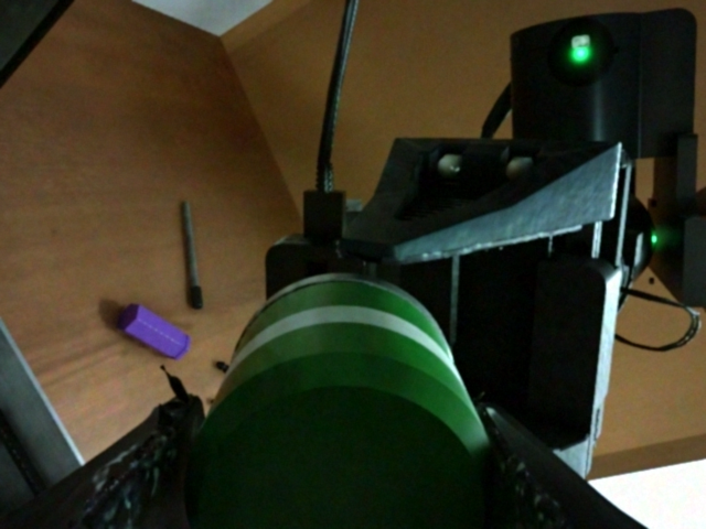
estimated 3D distance, the purple hexagonal prism located at column 170, row 344 to the long thin rod located at column 194, row 290	9.4 cm
the surface at column 107, row 31 compared to the purple hexagonal prism located at column 170, row 344, nearer	the purple hexagonal prism located at column 170, row 344
greater camera distance (the surface at column 373, row 88, the long thin rod located at column 194, row 290)	the surface at column 373, row 88
